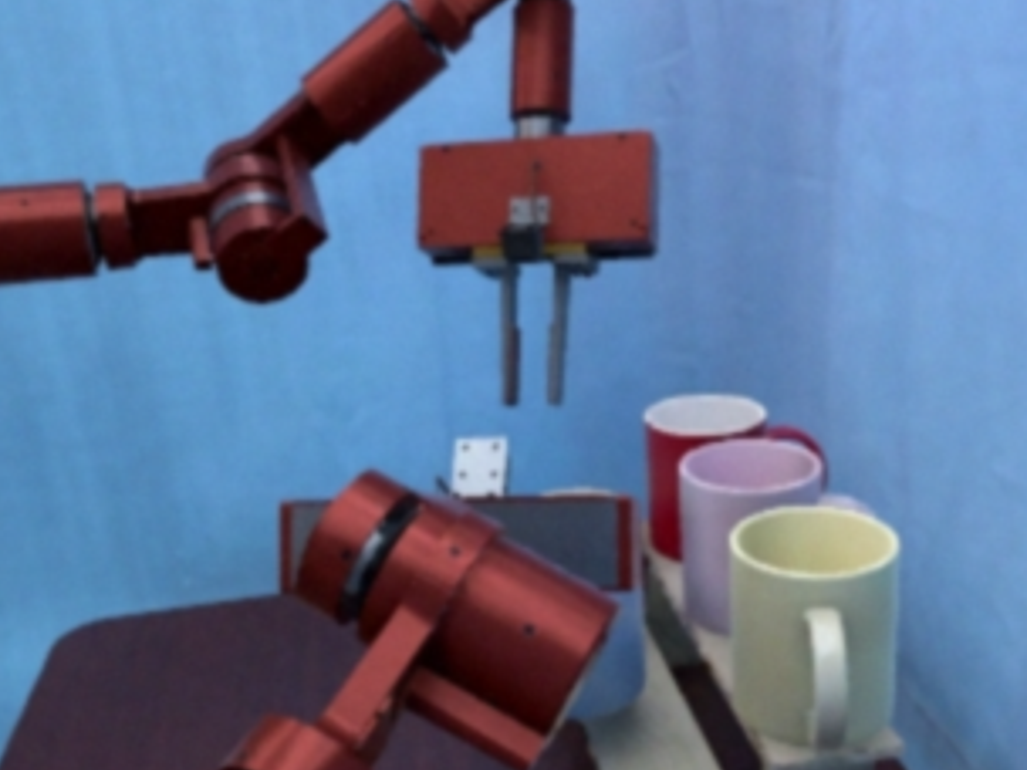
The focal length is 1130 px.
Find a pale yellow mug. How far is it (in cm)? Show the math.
Position in the image: (792, 663)
Opposite edges: (730, 628), (894, 628)
Span in pixels = 894 - 730 = 164 px
Real span ≈ 7.8 cm
Distance from the camera = focal length * real span / span in pixels = 1130 * 7.8 / 164 = 53.7 cm
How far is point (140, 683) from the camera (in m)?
0.89
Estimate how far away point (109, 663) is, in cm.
92.7
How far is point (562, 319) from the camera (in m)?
0.77
